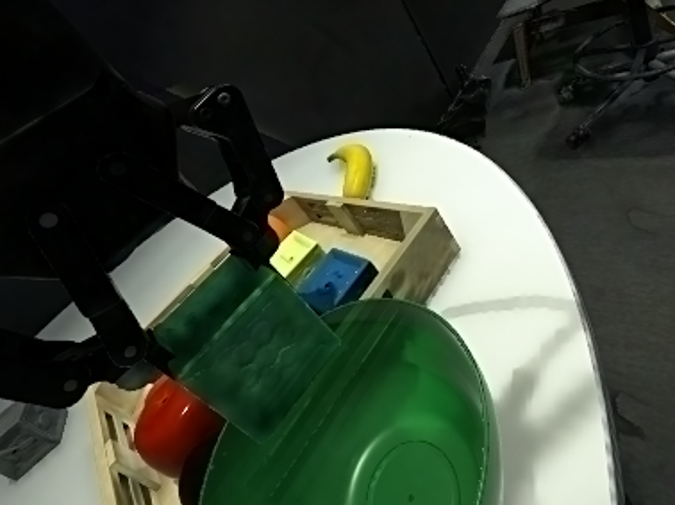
The picture puts the green cube at pixel (268, 359) at a depth of 18.7 cm.
The picture puts the spot at pixel (588, 464) at a depth of 20.7 cm.
The picture puts the gray cube at pixel (4, 455) at a depth of 51.1 cm.
The picture puts the spot at pixel (88, 2) at a depth of 94.1 cm.
The picture puts the banana at pixel (361, 161) at a depth of 51.3 cm.
The picture puts the spot at pixel (304, 161) at a depth of 73.1 cm.
The range from the camera to the spot at pixel (400, 49) is 179.8 cm.
Looking through the camera, the spot at pixel (83, 220) is about 14.8 cm away.
